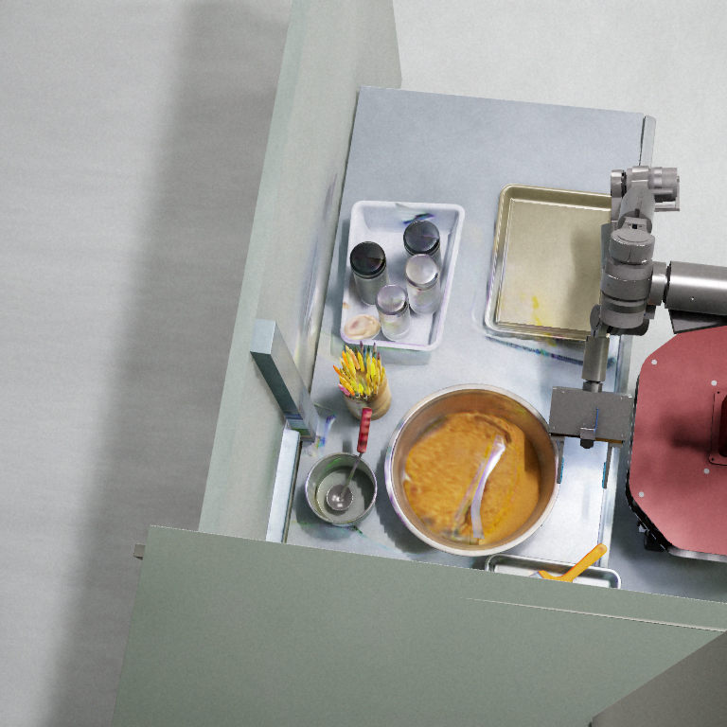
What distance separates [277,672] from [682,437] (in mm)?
1773

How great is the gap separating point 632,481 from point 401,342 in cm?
69.2

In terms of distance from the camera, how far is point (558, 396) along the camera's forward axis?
267.3cm

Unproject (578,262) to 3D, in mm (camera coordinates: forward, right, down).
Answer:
(2984, 440, -206)

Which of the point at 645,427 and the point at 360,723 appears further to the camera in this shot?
the point at 645,427

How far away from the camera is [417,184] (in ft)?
10.05

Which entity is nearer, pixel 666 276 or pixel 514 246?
pixel 666 276

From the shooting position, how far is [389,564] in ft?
5.82

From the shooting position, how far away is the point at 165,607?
1783mm

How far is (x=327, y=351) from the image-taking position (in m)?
2.98

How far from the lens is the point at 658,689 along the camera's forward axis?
103.3 centimetres

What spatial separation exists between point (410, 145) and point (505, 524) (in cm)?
83.4

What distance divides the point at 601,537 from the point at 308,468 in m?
0.59

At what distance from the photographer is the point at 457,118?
3.10 meters

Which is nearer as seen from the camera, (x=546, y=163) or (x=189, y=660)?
(x=189, y=660)

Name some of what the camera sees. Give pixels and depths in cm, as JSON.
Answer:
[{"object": "ladle", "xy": [340, 503], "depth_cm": 288.2}, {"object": "shaker", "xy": [372, 262], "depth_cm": 280.3}]

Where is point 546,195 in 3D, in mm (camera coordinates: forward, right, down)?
(3017, 379, -347)

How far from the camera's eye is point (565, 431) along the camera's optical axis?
2677 millimetres
